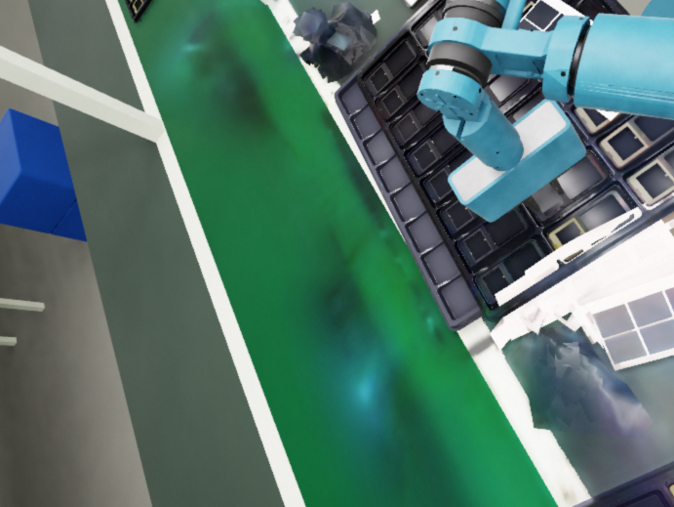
Estimate the distance that separates pixel [535, 68] and pixel [523, 258]. In cm, please.

It comes to 33.6 cm.

Compute the depth of pixel [289, 228] in camera coordinates. In cm, please.

Somewhere near 105.5 cm.

which is deeper pixel [535, 68] or pixel [333, 189]

That's pixel [333, 189].

At what distance from the camera does pixel [523, 258] appear, in cm?

Its depth is about 70.4 cm.

How far is pixel [332, 71] from me, looking through this camera, in cm?

I'd estimate 105.4 cm.

